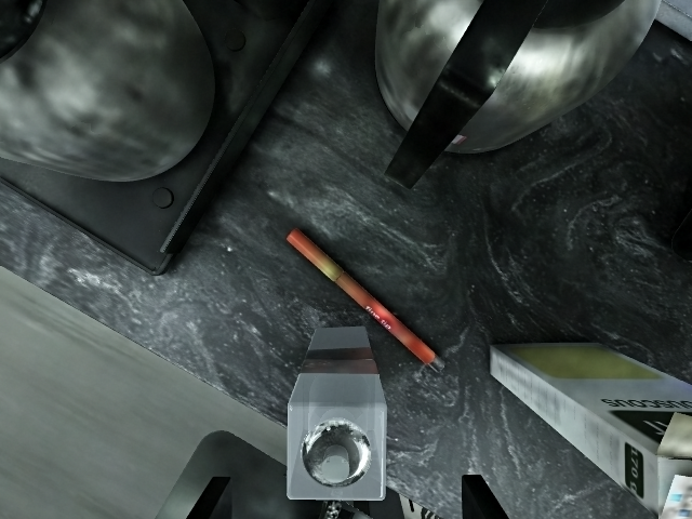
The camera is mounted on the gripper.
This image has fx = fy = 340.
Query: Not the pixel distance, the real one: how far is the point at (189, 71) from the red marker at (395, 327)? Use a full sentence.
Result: The segment joining the point at (189, 71) and the red marker at (395, 327) has a length of 10 in.
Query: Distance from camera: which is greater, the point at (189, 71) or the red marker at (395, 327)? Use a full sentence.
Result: Seen from the camera, of the point at (189, 71) and the red marker at (395, 327) the further one is the red marker at (395, 327).
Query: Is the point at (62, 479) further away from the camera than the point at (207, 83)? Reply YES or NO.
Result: YES
